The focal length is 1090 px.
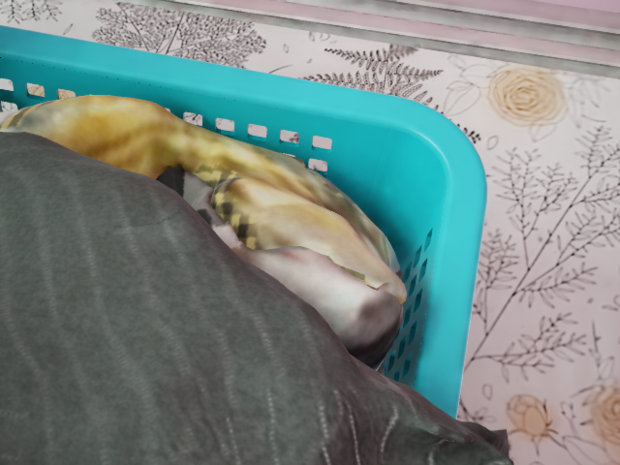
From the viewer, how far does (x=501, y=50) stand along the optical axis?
1.933 feet

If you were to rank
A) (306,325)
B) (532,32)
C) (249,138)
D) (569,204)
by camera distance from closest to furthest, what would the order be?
(306,325) < (249,138) < (569,204) < (532,32)

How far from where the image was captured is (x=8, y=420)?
0.276 meters

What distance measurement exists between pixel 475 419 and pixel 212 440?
212 millimetres

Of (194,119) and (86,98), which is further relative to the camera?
(194,119)

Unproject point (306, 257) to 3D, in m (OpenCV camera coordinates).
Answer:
(-0.001, 0.008, 0.356)

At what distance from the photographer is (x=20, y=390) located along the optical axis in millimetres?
280

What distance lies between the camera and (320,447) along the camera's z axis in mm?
281

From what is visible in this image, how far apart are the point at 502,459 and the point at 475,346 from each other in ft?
0.615

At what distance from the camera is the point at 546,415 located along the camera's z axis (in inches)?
18.35

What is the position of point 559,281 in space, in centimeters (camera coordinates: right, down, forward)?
(11.5, 2.2, 50.0)

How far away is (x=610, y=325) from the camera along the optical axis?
0.489 metres

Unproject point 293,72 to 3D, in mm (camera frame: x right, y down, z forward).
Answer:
(-9, -82, 558)

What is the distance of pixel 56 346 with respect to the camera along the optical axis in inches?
11.41

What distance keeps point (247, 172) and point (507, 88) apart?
0.677 ft

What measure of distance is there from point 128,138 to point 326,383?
15.6cm

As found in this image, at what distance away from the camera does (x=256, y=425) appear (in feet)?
0.922

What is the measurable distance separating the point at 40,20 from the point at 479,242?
29.4cm

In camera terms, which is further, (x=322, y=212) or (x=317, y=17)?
(x=317, y=17)

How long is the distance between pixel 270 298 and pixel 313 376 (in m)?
0.029

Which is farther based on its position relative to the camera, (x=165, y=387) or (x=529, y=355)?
(x=529, y=355)

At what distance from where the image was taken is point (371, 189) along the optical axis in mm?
440

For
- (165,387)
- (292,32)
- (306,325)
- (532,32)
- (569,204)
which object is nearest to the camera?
(165,387)
